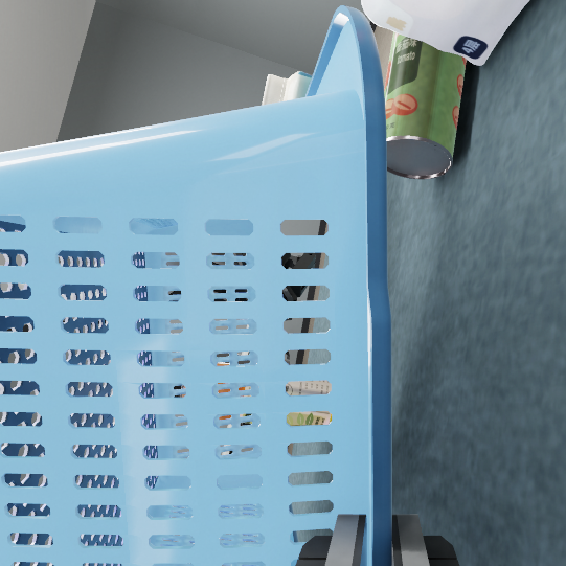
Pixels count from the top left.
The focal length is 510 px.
Of point (297, 217) and point (434, 3), the camera is closer to point (297, 217).
Of point (469, 414) and the blue basket @ (168, 170), the camera is closer to the blue basket @ (168, 170).
Of point (492, 309) and point (164, 304), the camera is closer to point (164, 304).
